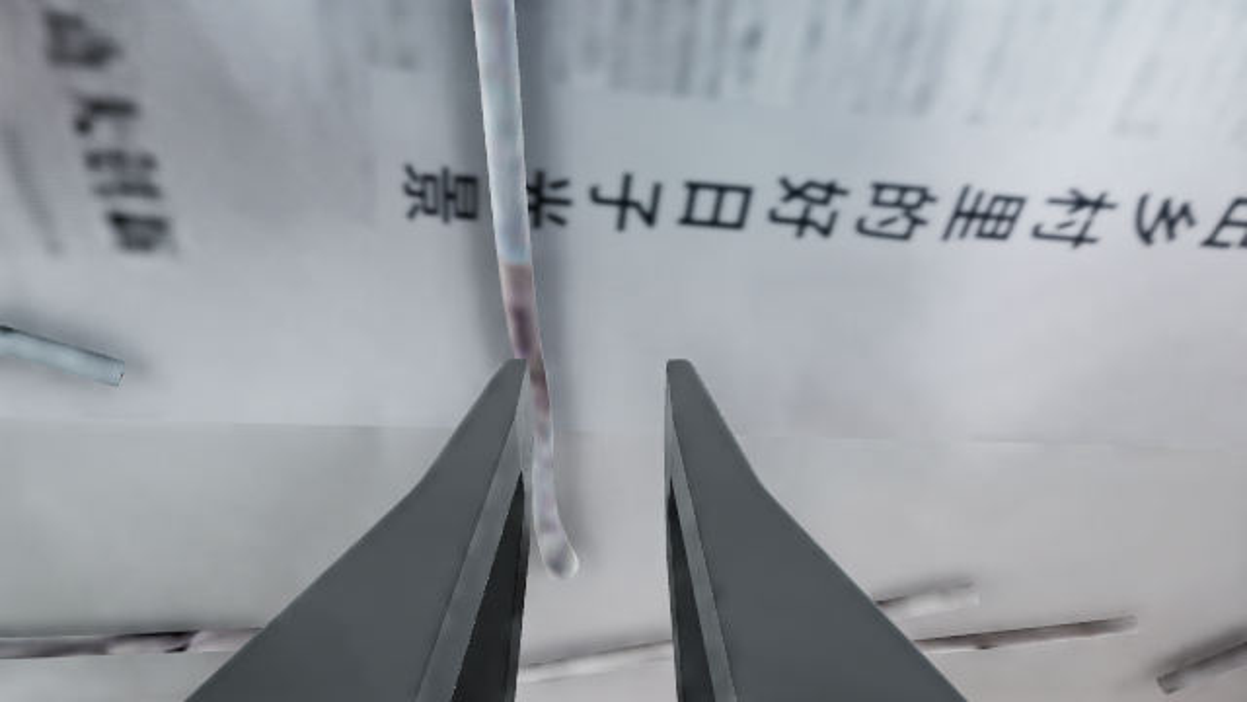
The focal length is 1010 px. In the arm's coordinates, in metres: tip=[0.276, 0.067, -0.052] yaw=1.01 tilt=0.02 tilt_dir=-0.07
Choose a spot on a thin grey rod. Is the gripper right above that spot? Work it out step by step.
Thin grey rod: at (509, 223)
Going straight down, the gripper lands at: (600, 260)
Gap right in the picture ≈ -0.013 m
Gap up in the picture ≈ 0.013 m
Picture right, in the arm's axes = (cos(yaw), sin(yaw)) = (cos(1.01), sin(1.01)) = (0.532, 0.847)
Picture up, in the arm's axes = (-sin(yaw), cos(yaw)) = (-0.847, 0.532)
Move = gap right · picture right + gap up · picture up = -0.013 · (0.532, 0.847) + 0.013 · (-0.847, 0.532) = (-0.018, -0.004) m
Goal = tip + move = (0.276, 0.067) + (-0.018, -0.004) = (0.258, 0.063) m
Distance to move = √((-0.018)² + (-0.004)²) = 0.018 m
Lined up (within 0.02 m)? 0.018 < 0.02, so yes
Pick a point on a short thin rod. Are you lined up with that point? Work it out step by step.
Short thin rod: at (22, 348)
Going straight down, the gripper lands at: (600, 260)
Gap right in the picture ≈ -0.093 m
Gap up in the picture ≈ -0.012 m
Picture right, in the arm's axes = (cos(yaw), sin(yaw)) = (cos(1.01), sin(1.01)) = (0.532, 0.847)
Picture up, in the arm's axes = (-sin(yaw), cos(yaw)) = (-0.847, 0.532)
Move = gap right · picture right + gap up · picture up = -0.093 · (0.532, 0.847) + (-0.012) · (-0.847, 0.532) = (-0.039, -0.085) m
Goal = tip + move = (0.276, 0.067) + (-0.039, -0.085) = (0.237, -0.018) m
Distance to move = √((-0.039)² + (-0.085)²) = 0.094 m
Lined up (within 0.02 m)? 0.094 ≥ 0.02, so no
